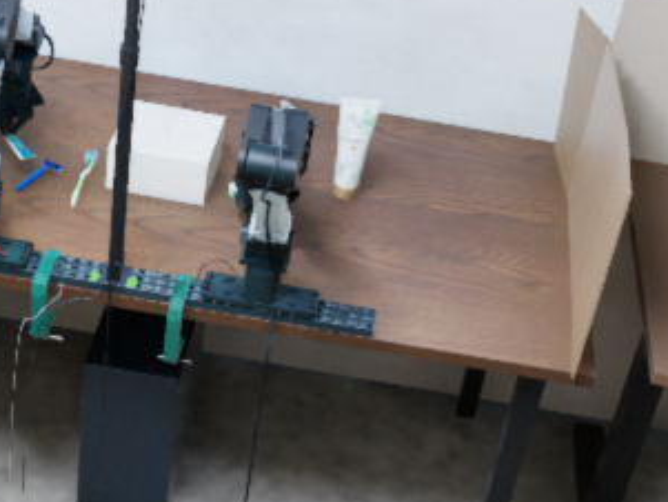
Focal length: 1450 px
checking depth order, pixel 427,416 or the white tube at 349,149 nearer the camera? white tube at 349,149
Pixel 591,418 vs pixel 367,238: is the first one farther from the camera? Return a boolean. True
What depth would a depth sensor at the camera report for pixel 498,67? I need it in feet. 10.1
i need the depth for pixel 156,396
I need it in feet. 9.3
